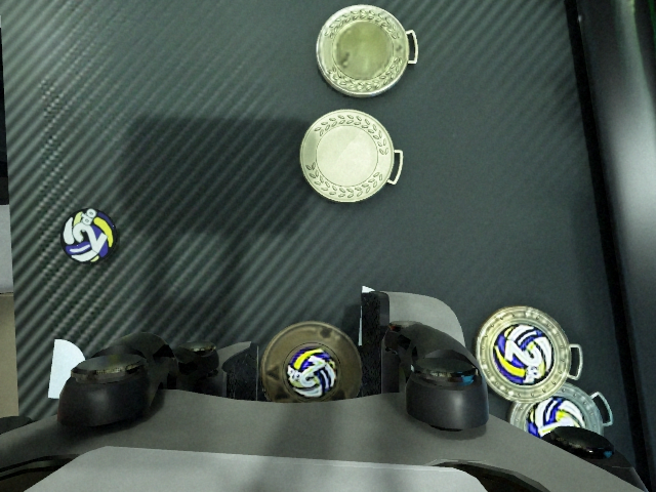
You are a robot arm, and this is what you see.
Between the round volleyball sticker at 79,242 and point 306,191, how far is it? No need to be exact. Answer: 9cm
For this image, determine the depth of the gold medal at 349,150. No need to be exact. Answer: 13cm
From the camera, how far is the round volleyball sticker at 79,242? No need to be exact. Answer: 13cm
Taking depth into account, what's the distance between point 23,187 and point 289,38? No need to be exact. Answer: 12cm
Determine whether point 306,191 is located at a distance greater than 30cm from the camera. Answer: no
